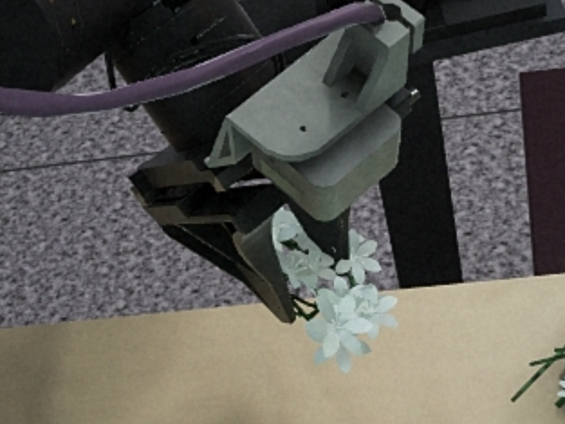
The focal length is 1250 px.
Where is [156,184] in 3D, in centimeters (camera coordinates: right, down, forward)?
(-5.5, -1.2, 53.9)

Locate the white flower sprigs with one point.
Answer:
(343, 332)

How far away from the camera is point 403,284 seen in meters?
1.028

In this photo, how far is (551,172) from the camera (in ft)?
3.710

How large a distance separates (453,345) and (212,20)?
26.6 cm

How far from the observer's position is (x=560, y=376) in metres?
0.653

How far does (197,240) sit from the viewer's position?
1.863 ft

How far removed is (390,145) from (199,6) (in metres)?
0.105

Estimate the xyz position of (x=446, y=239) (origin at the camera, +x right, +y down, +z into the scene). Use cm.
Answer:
(13.0, 2.2, 99.3)

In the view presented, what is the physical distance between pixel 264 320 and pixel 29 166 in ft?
4.213

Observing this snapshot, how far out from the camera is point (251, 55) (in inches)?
15.14

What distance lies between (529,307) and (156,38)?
295 millimetres

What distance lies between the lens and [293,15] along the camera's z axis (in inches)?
33.51

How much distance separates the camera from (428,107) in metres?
0.887

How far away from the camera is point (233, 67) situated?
1.259ft
